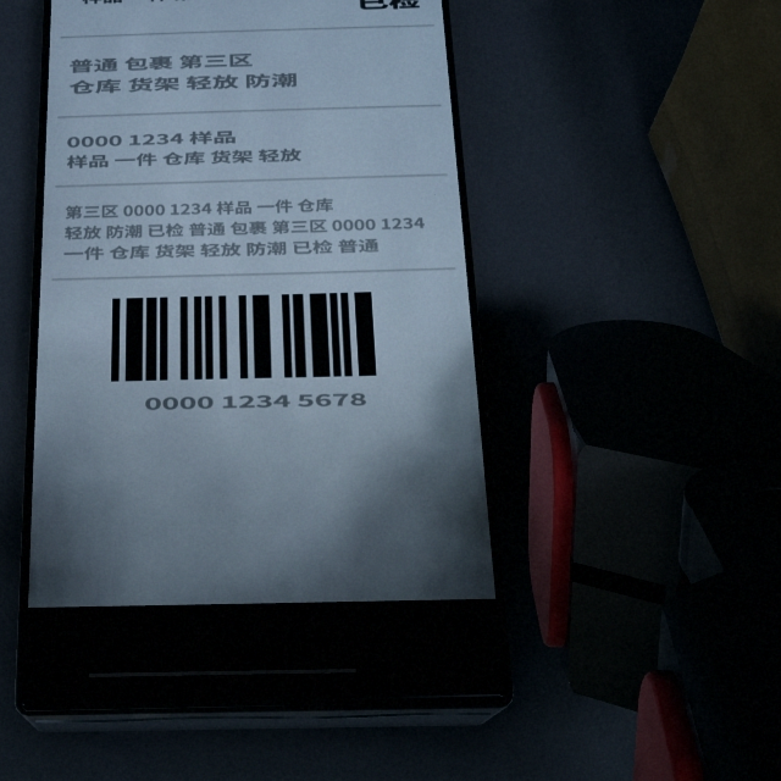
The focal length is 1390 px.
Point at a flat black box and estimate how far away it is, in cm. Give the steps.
Pixel: (173, 366)
Edge pixels: (28, 366), (482, 366)
Apparent size = 482 − 28 = 454 px
Real size ≈ 7.7 cm
Distance = focal length × real size ÷ apparent size = 1390 × 7.7 ÷ 454 = 23.6 cm
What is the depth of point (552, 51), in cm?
29.2
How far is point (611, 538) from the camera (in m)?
0.18
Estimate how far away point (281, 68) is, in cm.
25.9
